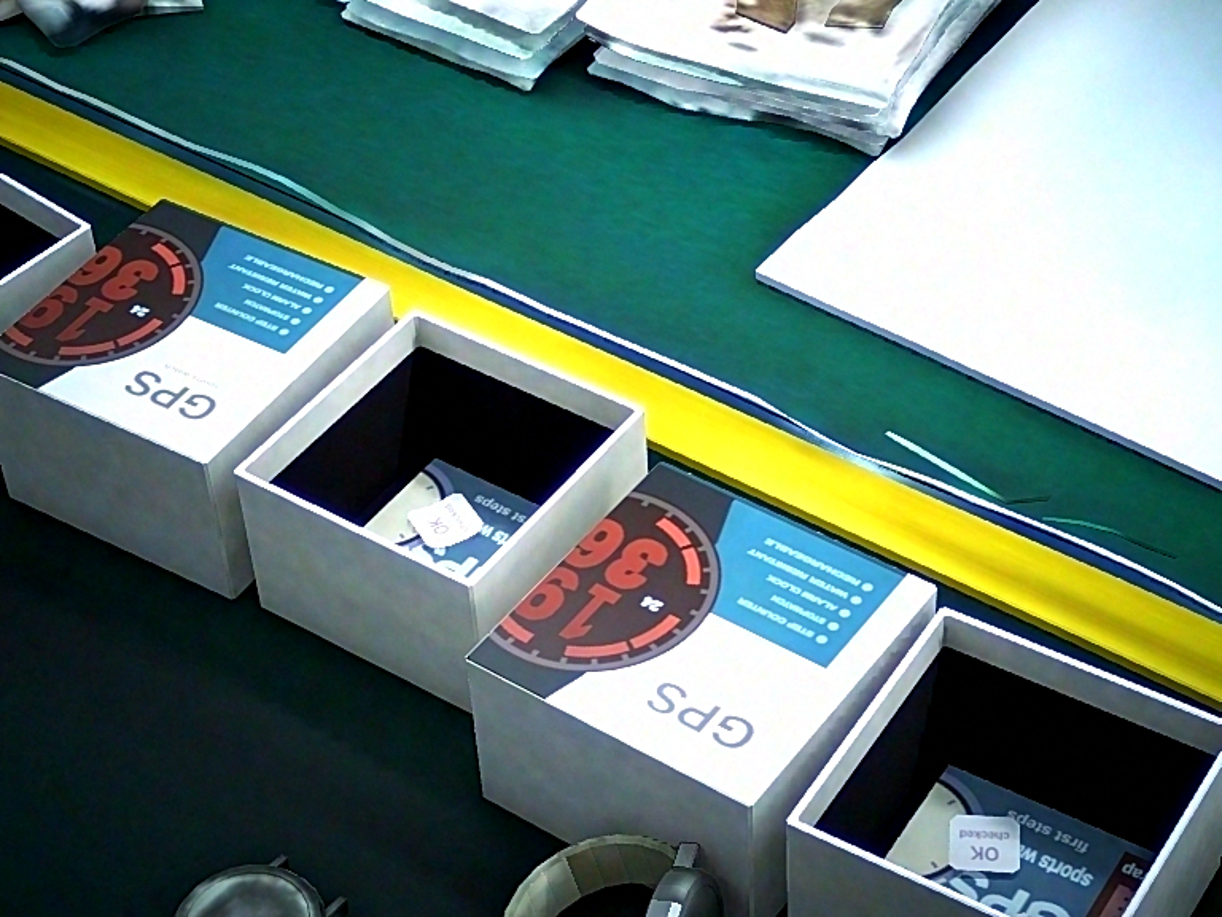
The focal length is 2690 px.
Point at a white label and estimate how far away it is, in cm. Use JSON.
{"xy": [966, 831], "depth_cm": 79.9}
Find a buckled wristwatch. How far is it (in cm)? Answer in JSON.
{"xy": [543, 890], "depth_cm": 77.9}
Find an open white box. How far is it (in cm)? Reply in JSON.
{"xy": [1171, 776], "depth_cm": 77.5}
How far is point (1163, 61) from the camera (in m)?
1.070
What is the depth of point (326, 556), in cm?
84.3
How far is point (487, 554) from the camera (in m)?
0.894
